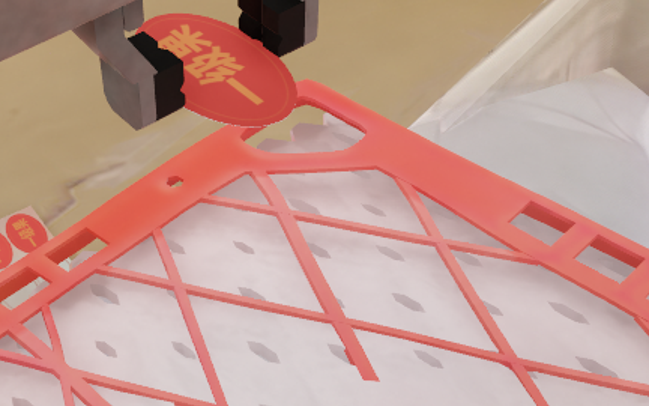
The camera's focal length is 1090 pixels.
Question: what is distance between the spot at (510, 388) and the spot at (167, 131)
Give it in inches. Reply in plain English.
Answer: It's about 32.7 inches.

Question: what is distance between the spot at (386, 263) and the spot at (436, 351)
Give it in inches. Reply in plain English.
Answer: It's about 1.5 inches.

Question: what is distance between the spot at (579, 405) and the spot at (206, 157)
Give it in inches. Reply in plain English.
Answer: It's about 5.5 inches.

Question: How far away from the viewer does the spot at (386, 263) sit? Give it in inches. Reply in plain English.
Answer: 13.1 inches or so.

Question: What distance is the spot at (364, 191) from the camera at? Give it in inches. Reply in plain English.
Answer: It's roughly 14.3 inches from the lens.

Question: Quick one: the spot at (579, 405) nearer the lens than the spot at (167, 131)? Write 1 for yes and 0 for no.
Answer: 1

Question: Who's closer to the camera, the spot at (436, 351) or the spot at (206, 157)? Reply in plain English.
Answer: The spot at (436, 351), it seems.

Question: Give me the depth of the spot at (510, 388). Give it in inches. Reply in plain English.
Answer: Somewhere near 11.7 inches.

